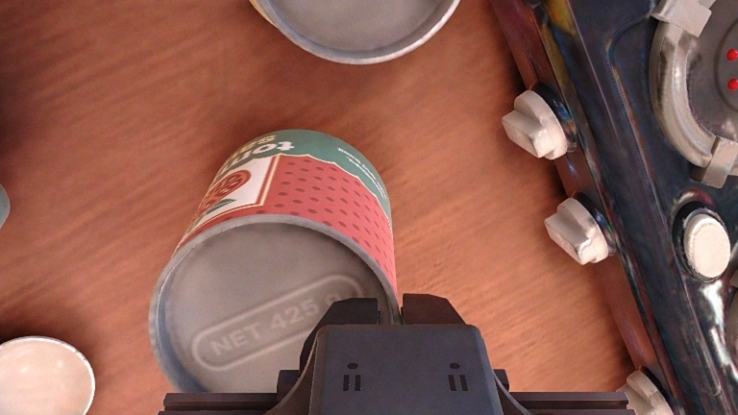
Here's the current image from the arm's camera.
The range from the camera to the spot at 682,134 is 27.2 centimetres.
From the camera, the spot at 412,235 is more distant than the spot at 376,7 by 8.1 centimetres.
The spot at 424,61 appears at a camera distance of 29.3 centimetres.
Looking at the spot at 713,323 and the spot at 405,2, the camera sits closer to the spot at 405,2.
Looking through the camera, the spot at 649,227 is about 28.5 centimetres away.
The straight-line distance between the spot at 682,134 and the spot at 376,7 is 11.8 centimetres.
